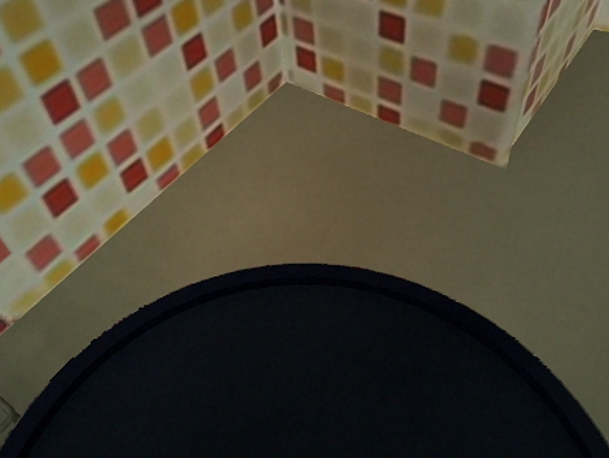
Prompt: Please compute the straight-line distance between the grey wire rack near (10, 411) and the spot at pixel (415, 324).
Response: Approximately 20.4 centimetres.

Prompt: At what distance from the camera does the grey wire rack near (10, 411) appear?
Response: Approximately 23.7 centimetres.

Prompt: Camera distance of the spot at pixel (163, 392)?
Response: Approximately 8.7 centimetres.

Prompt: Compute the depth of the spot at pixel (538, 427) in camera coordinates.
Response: Approximately 8.3 centimetres.

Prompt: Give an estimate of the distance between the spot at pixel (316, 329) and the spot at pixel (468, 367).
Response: Approximately 2.3 centimetres.

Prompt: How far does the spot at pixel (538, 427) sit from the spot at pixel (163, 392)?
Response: Approximately 5.3 centimetres.

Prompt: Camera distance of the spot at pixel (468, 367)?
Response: Approximately 8.9 centimetres.

